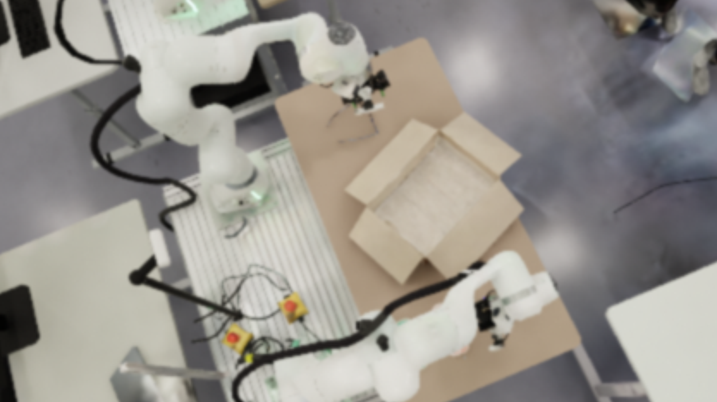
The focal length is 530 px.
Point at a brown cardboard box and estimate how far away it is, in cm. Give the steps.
Location: (380, 170)
Edges: (376, 262), (494, 134)
Size in pixels = sqrt((494 - 376)**2 + (262 - 134)**2) = 174 px
Physical size ~ 56.9 cm
Depth = focal length * physical size / size in pixels = 530 * 56.9 / 174 = 173.3 cm
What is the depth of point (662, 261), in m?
2.51
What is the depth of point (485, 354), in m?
1.62
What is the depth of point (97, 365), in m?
1.89
